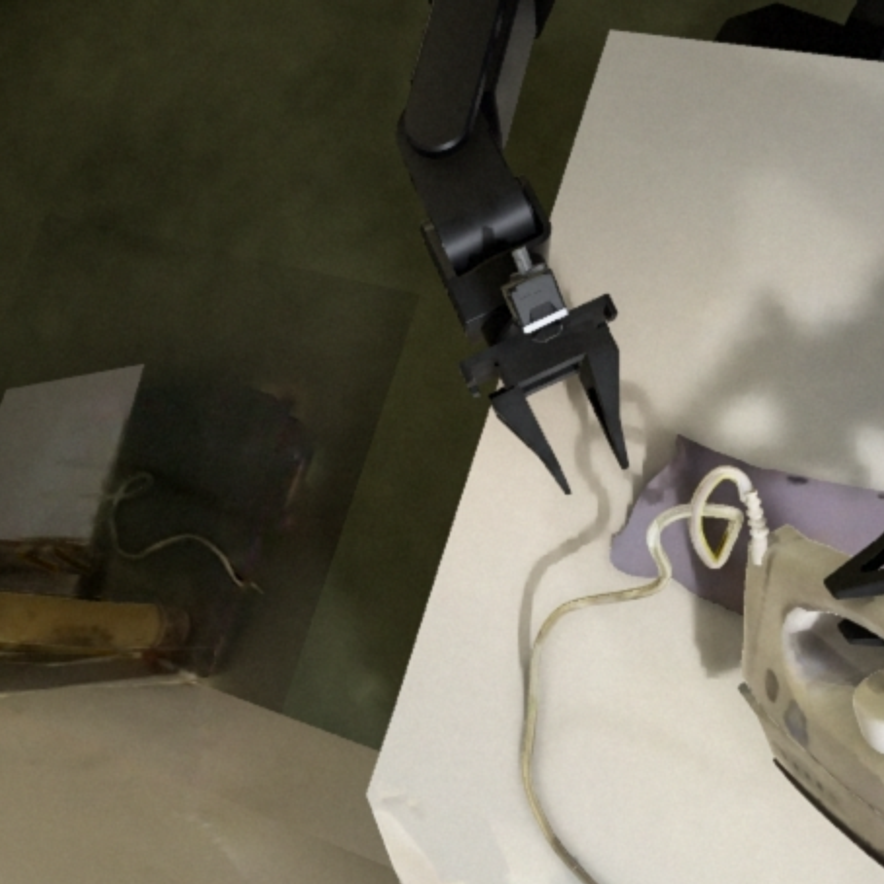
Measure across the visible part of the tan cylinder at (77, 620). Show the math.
Real span ≈ 9.4 cm
Edge pixels: (76, 647), (79, 599)
Apparent span = √((79 − 76)² + (647 − 599)²) = 48 px
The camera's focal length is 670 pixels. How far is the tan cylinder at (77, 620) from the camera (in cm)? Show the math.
Distance = focal length × real span / apparent span = 670 × 9.4 / 48 = 131.2 cm
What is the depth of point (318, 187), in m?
1.525
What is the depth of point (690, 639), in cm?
47.2
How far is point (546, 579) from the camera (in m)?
0.496
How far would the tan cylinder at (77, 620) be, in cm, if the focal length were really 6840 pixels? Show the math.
Distance = focal length × real span / apparent span = 6840 × 9.4 / 48 = 1339.5 cm
